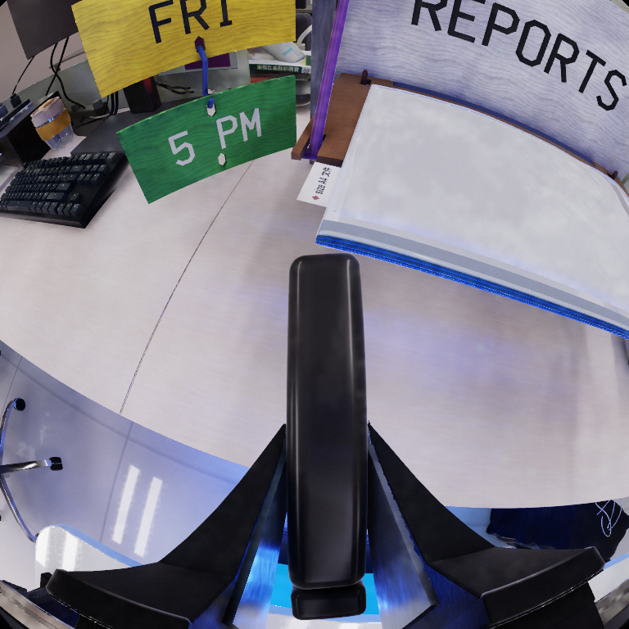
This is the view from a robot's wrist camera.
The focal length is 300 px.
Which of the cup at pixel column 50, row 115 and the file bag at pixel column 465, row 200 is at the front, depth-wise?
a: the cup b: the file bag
b
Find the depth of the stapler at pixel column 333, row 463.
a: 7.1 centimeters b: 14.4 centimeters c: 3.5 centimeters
a
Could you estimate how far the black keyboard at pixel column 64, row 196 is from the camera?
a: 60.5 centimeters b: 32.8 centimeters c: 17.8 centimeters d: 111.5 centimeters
b
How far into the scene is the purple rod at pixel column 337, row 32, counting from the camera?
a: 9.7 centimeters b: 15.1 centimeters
b
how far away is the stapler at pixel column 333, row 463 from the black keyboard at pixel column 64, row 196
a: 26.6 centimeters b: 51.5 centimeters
b
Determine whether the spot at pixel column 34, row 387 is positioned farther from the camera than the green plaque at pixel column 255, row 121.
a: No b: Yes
b
